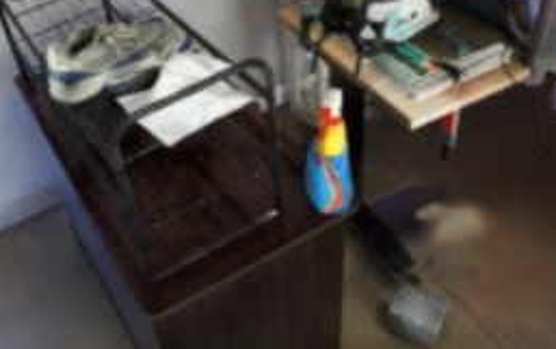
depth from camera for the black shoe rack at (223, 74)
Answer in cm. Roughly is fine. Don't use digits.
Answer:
ninety-five centimetres
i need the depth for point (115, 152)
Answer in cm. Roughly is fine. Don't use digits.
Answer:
ninety-one centimetres
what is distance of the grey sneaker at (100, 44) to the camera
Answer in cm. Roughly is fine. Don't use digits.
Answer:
one hundred three centimetres
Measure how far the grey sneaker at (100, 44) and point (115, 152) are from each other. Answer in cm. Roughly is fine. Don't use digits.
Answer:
twenty-four centimetres
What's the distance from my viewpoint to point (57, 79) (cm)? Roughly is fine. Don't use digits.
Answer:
one hundred two centimetres
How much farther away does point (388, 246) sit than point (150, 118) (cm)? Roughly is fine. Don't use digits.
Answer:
one hundred five centimetres
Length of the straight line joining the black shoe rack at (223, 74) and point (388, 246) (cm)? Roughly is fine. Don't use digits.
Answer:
one hundred twenty-three centimetres
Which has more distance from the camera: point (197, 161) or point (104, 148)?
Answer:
point (197, 161)
